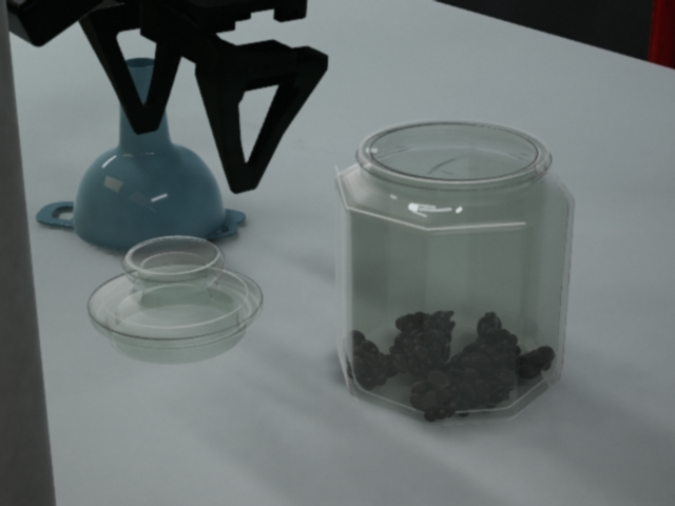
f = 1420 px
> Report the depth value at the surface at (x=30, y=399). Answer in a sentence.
From where the picture was taken, the surface at (x=30, y=399) is about 375 millimetres away.
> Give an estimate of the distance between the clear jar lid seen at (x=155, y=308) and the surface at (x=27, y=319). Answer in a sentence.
A straight line from the clear jar lid seen at (x=155, y=308) to the surface at (x=27, y=319) would be 396 millimetres long.
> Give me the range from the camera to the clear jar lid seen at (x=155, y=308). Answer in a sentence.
From the viewpoint of this photo, the clear jar lid seen at (x=155, y=308) is 765 millimetres away.
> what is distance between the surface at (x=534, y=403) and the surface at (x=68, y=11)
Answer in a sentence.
The surface at (x=534, y=403) and the surface at (x=68, y=11) sit about 301 millimetres from each other.
